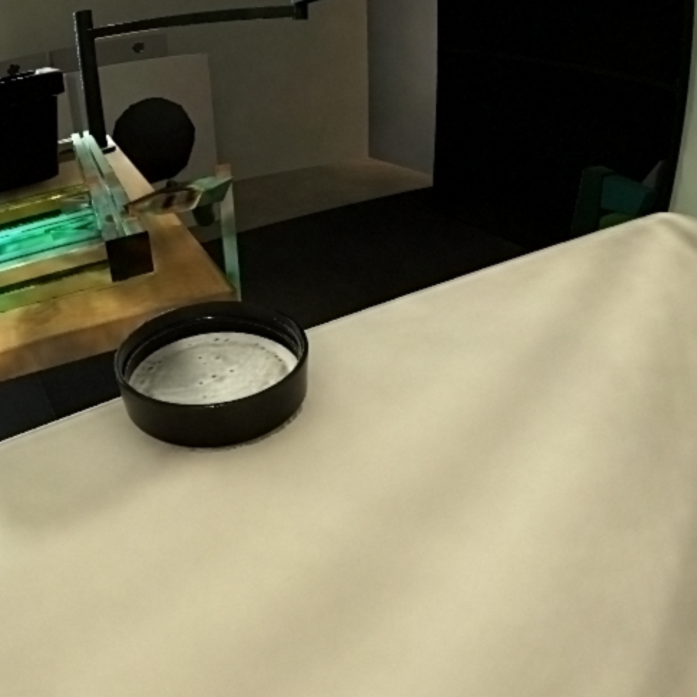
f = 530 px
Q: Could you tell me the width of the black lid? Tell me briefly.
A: Just about 4.9 cm.
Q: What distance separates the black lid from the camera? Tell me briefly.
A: About 13.8 cm.
